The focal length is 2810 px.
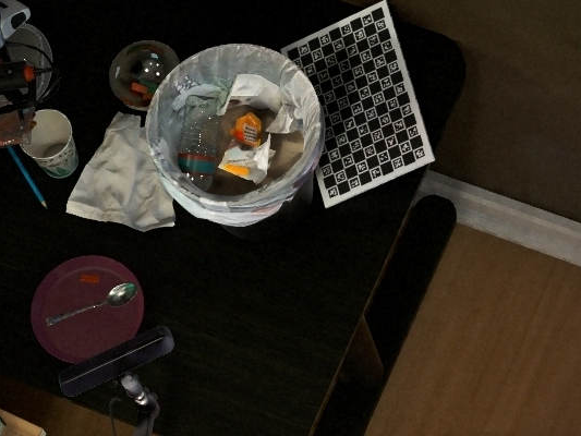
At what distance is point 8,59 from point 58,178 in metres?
0.339

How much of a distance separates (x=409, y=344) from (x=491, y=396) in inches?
7.28

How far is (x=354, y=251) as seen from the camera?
4.525 metres

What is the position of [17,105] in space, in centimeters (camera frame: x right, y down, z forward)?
(-41.3, -17.1, 426.3)

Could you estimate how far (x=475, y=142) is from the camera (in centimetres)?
505.3

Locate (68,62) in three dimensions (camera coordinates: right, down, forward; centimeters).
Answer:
(-37.5, -26.2, 473.7)

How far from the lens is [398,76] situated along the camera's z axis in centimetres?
456.2

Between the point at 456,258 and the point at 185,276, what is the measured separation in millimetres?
871

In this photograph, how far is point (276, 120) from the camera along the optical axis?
4.416 m

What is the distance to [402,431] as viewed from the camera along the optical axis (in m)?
5.167

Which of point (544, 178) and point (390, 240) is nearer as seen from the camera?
point (390, 240)

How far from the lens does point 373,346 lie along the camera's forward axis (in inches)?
198.86

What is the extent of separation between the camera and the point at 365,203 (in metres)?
4.554

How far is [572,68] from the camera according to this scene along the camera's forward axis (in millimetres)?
4543

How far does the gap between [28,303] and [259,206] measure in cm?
49.2

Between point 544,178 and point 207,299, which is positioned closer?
point 207,299

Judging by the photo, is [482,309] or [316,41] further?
[482,309]
